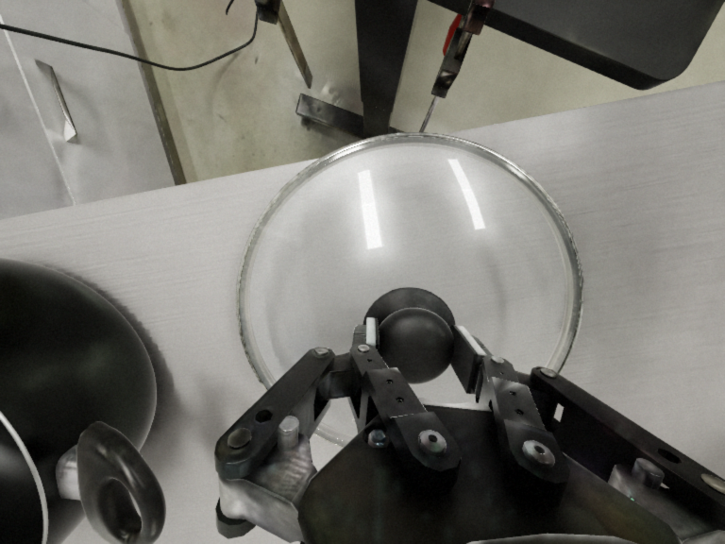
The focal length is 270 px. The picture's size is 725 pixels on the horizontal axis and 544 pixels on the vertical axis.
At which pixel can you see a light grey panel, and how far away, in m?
[109,11], 0.839 m

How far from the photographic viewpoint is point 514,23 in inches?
8.89

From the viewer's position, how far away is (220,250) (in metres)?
0.228

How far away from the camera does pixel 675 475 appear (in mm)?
70

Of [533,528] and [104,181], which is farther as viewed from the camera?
[104,181]

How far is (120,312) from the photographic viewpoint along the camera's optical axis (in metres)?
0.242

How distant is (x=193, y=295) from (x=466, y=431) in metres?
0.243

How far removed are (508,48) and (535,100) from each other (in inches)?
8.35

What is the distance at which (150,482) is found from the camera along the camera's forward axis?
5.78 inches

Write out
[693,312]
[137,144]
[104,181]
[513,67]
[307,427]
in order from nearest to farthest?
1. [307,427]
2. [693,312]
3. [104,181]
4. [137,144]
5. [513,67]

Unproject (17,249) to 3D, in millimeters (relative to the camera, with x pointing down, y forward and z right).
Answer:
(-19, 230, -299)

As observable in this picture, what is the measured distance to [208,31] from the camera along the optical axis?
0.977 m

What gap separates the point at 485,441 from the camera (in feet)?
0.253

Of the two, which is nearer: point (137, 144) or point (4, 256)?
point (4, 256)

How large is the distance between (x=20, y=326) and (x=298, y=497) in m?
0.227

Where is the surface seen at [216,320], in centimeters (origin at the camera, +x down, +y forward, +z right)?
(4.4, 24.2, -13.3)

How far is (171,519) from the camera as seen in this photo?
0.295 meters
